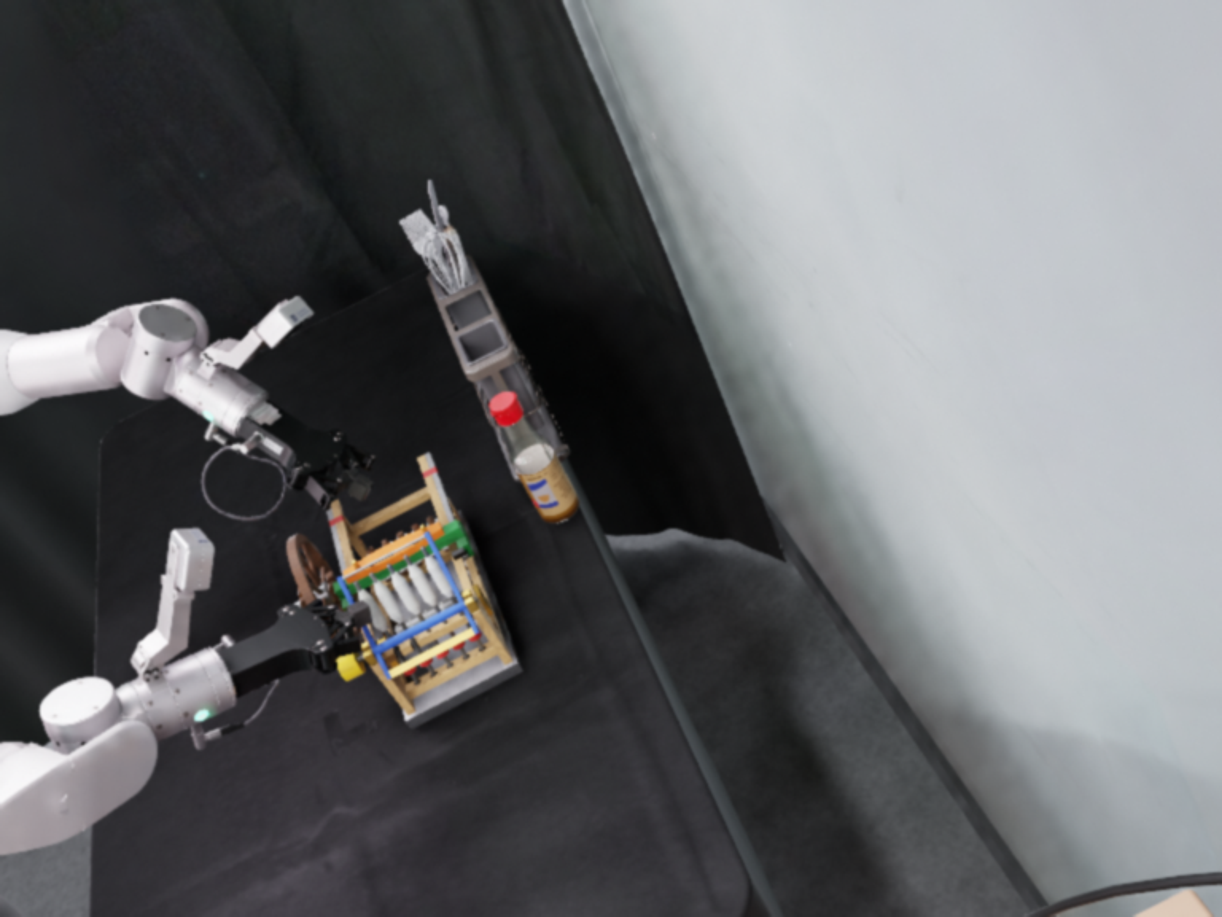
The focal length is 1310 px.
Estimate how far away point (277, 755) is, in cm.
133.5
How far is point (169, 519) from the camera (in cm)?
170.7
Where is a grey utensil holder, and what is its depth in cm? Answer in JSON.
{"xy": [502, 358], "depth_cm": 138.9}
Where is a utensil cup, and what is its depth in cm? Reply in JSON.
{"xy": [492, 335], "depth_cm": 145.5}
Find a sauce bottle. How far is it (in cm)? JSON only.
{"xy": [544, 467], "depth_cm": 138.2}
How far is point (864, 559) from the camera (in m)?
1.665
